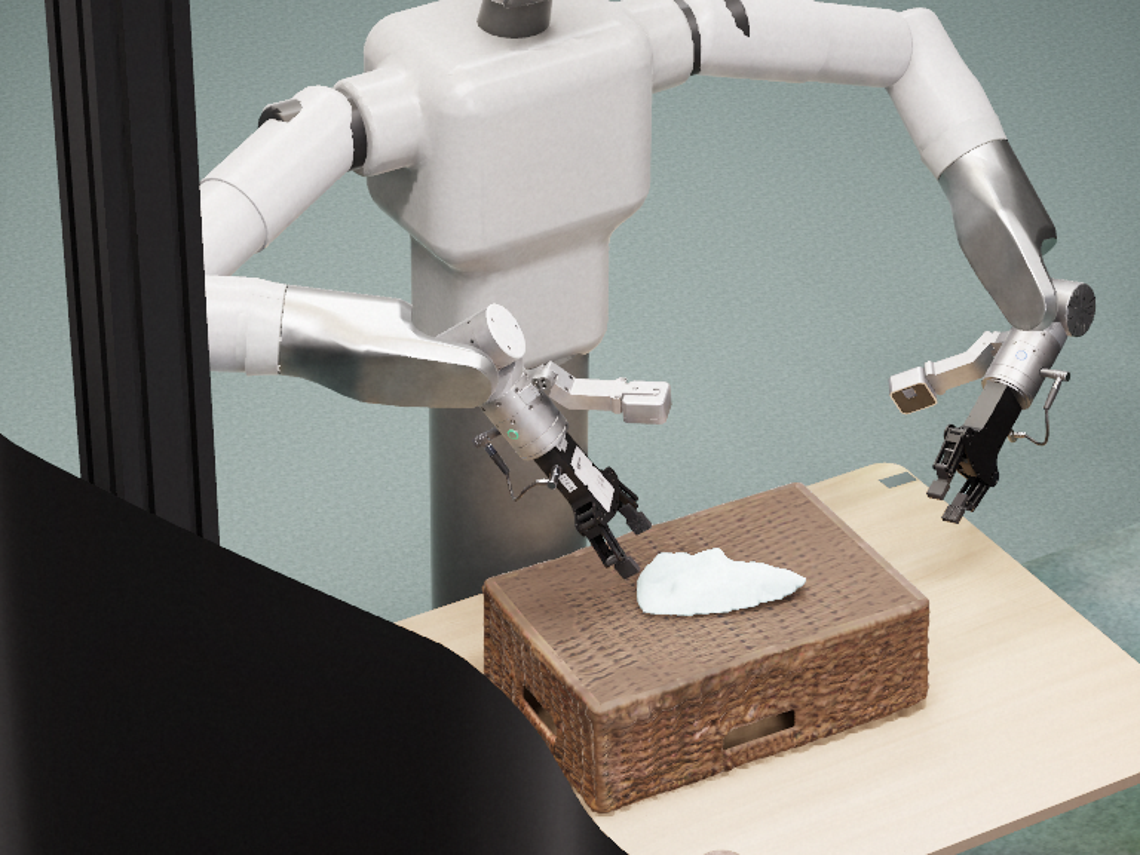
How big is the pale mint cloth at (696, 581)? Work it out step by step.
Real size ≈ 15.6 cm
Endpoints: (637, 588), (792, 572)
Apparent size = √((792 − 637)² + (588 − 572)²) = 156 px
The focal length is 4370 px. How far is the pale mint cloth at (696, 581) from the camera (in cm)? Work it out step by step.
Distance = focal length × real size ÷ apparent size = 4370 × 15.6 ÷ 156 = 437.0 cm
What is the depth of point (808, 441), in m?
5.972
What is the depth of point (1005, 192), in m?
4.600
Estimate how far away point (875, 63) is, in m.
4.623
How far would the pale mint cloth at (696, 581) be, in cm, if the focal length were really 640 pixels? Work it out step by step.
Distance = focal length × real size ÷ apparent size = 640 × 15.6 ÷ 156 = 64.0 cm
